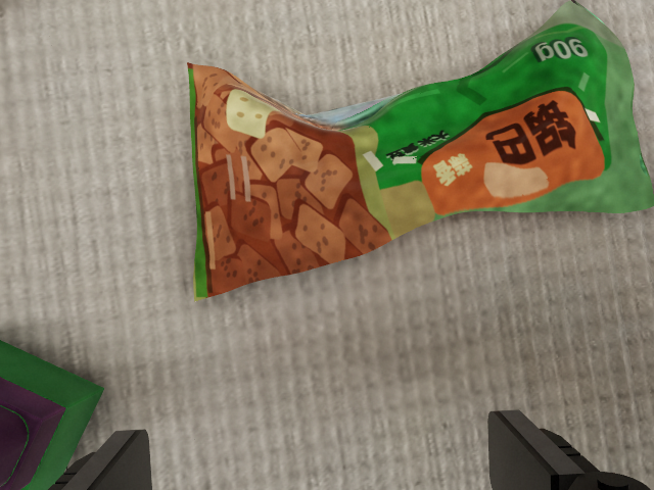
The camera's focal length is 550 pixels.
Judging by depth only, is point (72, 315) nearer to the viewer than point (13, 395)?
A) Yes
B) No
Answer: B
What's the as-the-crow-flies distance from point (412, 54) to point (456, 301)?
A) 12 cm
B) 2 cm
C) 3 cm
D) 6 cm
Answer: A
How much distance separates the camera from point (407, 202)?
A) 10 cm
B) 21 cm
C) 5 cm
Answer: B
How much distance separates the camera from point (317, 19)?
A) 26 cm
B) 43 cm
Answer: A
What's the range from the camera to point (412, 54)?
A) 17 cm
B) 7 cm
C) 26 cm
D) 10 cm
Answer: C
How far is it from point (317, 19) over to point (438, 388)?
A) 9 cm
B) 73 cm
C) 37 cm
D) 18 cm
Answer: D
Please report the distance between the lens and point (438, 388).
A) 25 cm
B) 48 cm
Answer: A
